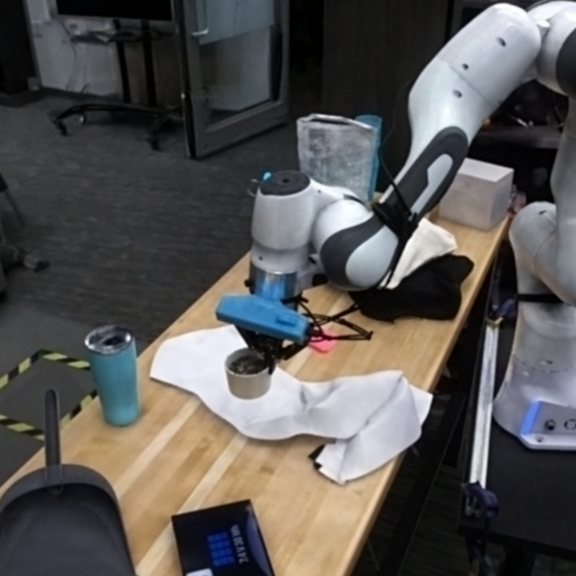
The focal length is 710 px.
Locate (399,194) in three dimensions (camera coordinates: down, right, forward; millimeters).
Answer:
(-120, 145, 940)

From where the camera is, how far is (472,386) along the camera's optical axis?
2449 mm

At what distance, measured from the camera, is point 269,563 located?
102.5cm

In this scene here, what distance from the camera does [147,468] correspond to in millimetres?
1237

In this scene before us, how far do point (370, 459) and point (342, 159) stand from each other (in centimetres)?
107.4

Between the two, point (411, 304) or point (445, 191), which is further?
point (411, 304)

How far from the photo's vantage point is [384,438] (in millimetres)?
1253

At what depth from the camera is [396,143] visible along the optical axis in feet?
8.120

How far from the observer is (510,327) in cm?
269.7

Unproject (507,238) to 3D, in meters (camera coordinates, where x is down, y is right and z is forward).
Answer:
(-0.168, 0.761, 2.506)

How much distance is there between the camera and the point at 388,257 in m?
0.976

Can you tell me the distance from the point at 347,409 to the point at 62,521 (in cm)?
52.3

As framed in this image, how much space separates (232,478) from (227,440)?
3.75 inches

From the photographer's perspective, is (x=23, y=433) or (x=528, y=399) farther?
(x=23, y=433)

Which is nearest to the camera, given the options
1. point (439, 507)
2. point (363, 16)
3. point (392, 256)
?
point (392, 256)

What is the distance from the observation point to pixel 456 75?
0.947 meters

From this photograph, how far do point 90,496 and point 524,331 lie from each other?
2.563 ft
